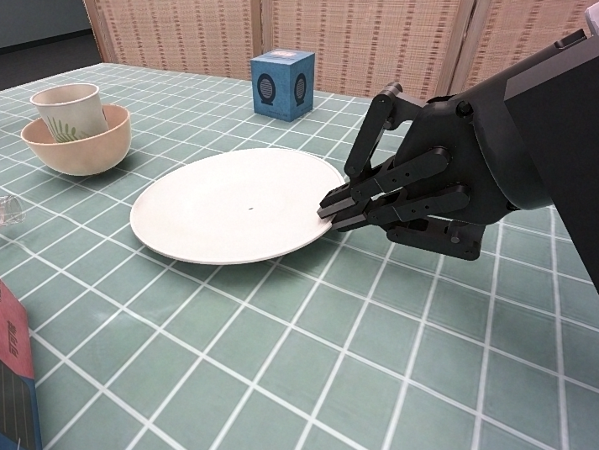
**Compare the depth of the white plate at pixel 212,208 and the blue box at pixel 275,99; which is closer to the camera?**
white plate

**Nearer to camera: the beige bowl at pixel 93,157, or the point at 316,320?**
point at 316,320

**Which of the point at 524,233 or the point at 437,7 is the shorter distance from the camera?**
point at 524,233

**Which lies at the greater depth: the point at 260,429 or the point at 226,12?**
point at 226,12

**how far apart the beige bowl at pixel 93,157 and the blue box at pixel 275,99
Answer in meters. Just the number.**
0.264

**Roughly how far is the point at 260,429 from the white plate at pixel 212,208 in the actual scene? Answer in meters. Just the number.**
0.207

